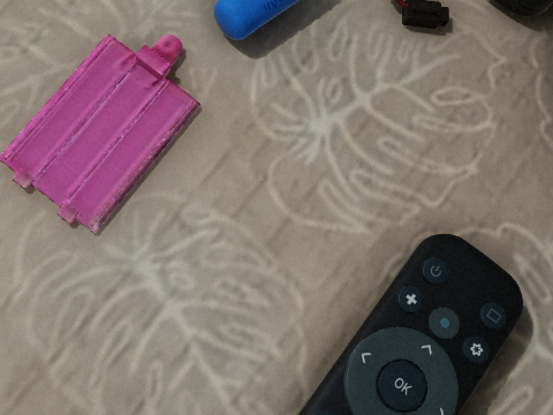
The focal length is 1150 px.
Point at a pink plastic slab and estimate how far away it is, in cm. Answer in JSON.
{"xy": [53, 156], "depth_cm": 34.8}
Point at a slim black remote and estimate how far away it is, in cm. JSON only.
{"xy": [433, 352], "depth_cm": 33.6}
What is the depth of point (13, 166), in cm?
34.6
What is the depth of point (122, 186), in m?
0.35
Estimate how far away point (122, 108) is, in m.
0.36
